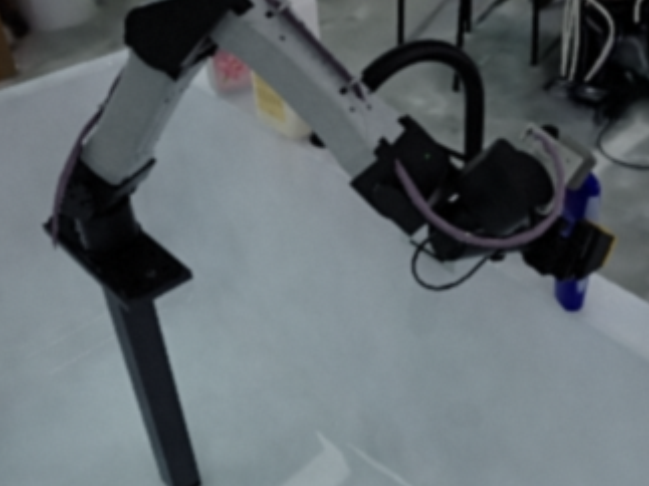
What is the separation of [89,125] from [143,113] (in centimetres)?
8.8

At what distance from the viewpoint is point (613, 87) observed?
2403 mm

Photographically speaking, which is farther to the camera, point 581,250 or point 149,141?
point 149,141

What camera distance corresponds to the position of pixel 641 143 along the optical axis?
7.027 feet

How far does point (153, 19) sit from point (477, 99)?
377 millimetres

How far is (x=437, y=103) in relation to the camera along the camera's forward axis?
7.881 feet

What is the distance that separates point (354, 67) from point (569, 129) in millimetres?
781

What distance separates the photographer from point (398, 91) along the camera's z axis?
8.126 ft

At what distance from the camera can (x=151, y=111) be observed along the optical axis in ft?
2.691

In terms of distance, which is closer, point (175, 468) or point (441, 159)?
point (441, 159)

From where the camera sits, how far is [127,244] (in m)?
1.010

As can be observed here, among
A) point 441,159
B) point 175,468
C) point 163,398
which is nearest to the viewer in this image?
point 441,159

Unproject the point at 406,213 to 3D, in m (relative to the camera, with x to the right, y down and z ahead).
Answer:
(0.076, -0.027, 0.710)

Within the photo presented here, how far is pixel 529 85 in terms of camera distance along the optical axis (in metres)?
2.451

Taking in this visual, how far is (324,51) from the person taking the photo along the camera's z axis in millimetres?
691

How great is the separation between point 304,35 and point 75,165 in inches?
13.59

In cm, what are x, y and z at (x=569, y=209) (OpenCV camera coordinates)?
(26.4, -3.5, 81.4)

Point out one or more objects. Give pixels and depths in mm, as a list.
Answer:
- black gooseneck tub spout [404, 57]: 806 mm
